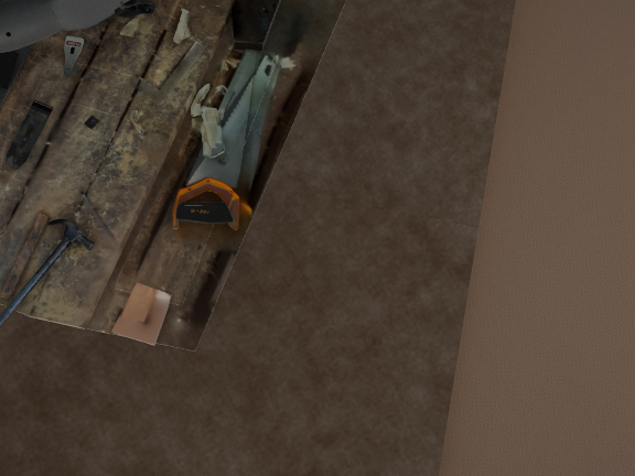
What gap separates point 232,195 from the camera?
2.306 metres

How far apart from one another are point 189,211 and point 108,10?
519 millimetres

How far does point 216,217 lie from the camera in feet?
7.486

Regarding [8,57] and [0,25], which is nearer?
[0,25]

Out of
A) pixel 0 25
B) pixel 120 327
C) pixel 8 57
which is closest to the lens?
pixel 0 25

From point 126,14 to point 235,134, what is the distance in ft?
1.361

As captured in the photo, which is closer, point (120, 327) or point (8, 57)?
point (120, 327)

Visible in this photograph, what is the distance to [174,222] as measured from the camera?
2.279 m

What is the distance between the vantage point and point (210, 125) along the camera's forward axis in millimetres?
2343

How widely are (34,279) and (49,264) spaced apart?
0.046 m

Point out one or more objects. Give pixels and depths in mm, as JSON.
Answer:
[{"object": "wood shaving", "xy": [211, 137], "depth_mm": 2334}, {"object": "hand saw", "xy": [225, 176], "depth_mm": 2326}, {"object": "pinkish-tan wooden block", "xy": [130, 324], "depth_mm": 2234}, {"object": "dark block", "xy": [255, 8], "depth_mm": 2402}]

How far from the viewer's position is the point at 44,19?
199.5 centimetres

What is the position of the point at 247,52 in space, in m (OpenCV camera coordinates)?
(-0.182, -0.479, 2.413)

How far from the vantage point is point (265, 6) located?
2407 mm

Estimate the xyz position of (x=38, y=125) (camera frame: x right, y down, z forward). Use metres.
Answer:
(-0.683, -0.276, 2.293)

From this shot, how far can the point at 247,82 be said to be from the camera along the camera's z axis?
2.393 m

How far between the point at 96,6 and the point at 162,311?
28.41 inches

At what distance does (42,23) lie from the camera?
1.998 meters
